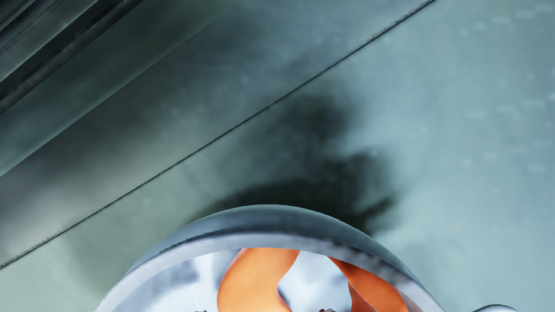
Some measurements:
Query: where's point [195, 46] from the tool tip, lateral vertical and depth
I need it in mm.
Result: Move 28 millimeters to the left, 112 millimeters up and 18 millimeters forward.
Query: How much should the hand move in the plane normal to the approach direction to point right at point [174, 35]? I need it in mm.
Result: To center point [174, 35] on the tool axis, the gripper moves 36 millimeters to the left and 116 millimeters up.
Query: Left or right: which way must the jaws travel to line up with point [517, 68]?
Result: Looks like right.
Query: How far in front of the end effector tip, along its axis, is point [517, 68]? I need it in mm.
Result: That'd be 11 millimeters.
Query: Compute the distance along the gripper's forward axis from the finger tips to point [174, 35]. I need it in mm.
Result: Around 19 millimeters forward.
